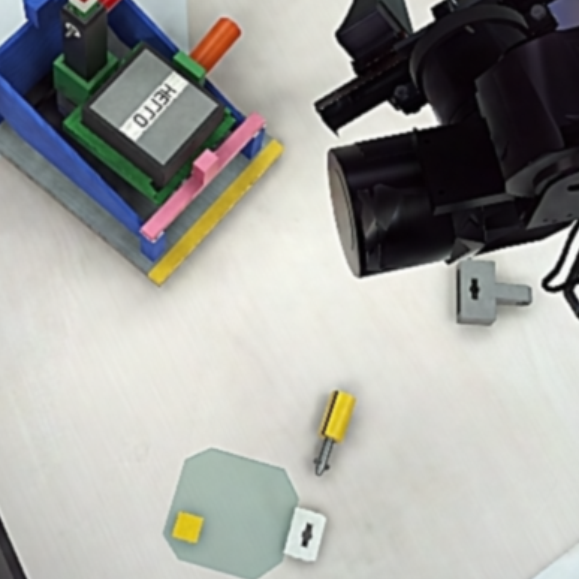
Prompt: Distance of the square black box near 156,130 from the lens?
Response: Roughly 80.6 cm

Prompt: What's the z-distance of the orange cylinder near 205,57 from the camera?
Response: Roughly 83.1 cm

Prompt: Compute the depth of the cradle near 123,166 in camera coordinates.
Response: Roughly 82.0 cm

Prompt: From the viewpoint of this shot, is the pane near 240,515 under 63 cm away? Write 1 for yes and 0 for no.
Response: 0

